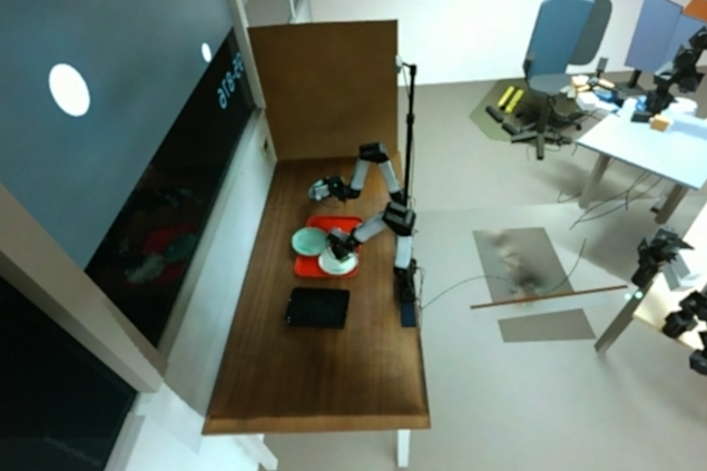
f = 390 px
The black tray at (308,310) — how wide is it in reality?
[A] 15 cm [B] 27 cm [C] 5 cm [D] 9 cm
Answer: [B] 27 cm
